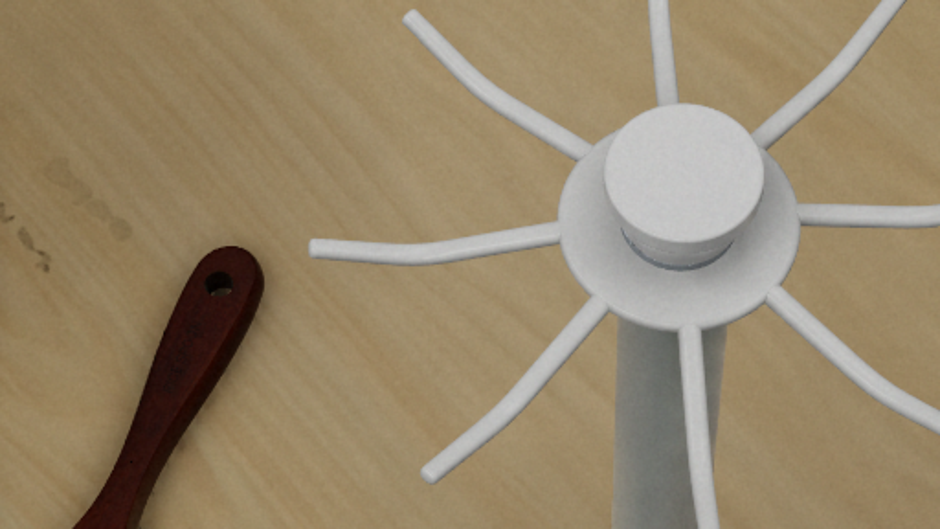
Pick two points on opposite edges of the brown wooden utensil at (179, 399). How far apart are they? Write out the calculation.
Physical size: about 1.9 cm
Edges: (145, 382), (199, 409)
Size in the image = sqrt((199 - 145)^2 + (409 - 382)^2) = 60 px
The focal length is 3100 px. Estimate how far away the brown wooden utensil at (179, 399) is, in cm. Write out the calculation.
Distance = focal length * physical size / size in the image = 3100 * 1.9 / 60 = 98.2 cm
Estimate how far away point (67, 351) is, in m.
0.983
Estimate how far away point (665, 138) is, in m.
0.488
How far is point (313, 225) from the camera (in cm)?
100.2
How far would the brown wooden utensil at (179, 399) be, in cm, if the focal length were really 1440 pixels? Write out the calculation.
Distance = focal length * physical size / size in the image = 1440 * 1.9 / 60 = 45.6 cm
